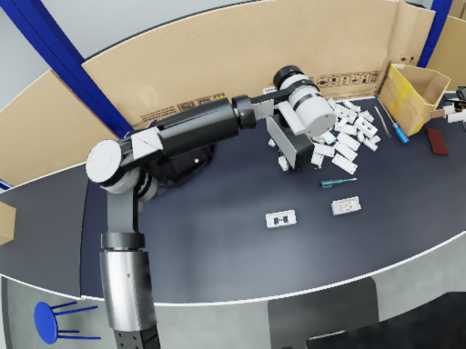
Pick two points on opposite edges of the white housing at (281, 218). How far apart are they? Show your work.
Actual size: about 7.9 cm
Endpoints: (266, 221), (294, 216)
Size in pixels = sqrt((294 - 266)^2 + (221 - 216)^2) = 28 px
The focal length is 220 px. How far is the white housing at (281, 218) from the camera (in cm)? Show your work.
Distance from the camera = focal length * actual size / size in pixels = 220 * 7.9 / 28 = 62.1 cm
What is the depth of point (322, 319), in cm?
78.3
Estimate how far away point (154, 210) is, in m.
0.68
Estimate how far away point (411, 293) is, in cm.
92.9
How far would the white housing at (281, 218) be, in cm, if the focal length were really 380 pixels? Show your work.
Distance from the camera = focal length * actual size / size in pixels = 380 * 7.9 / 28 = 107.2 cm
